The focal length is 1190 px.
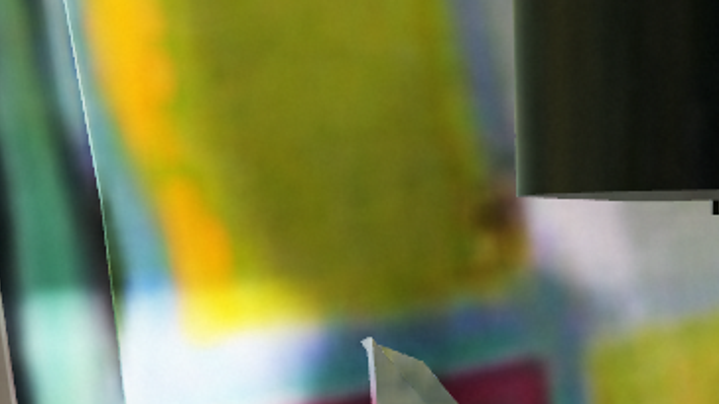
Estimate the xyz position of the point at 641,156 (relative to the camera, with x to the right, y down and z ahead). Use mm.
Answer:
(11, -2, 45)

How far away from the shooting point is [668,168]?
0.04m

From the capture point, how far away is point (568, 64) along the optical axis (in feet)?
0.15

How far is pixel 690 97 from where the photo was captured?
45 mm

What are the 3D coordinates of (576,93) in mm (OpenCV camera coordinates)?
(9, -4, 46)

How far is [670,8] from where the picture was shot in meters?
0.04

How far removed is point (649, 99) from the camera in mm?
45

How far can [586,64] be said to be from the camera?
46mm

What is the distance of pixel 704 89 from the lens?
45 millimetres

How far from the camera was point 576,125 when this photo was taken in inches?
1.83

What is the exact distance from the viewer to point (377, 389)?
10.5 centimetres

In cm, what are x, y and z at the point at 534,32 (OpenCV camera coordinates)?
(0.7, -0.7, 4.8)
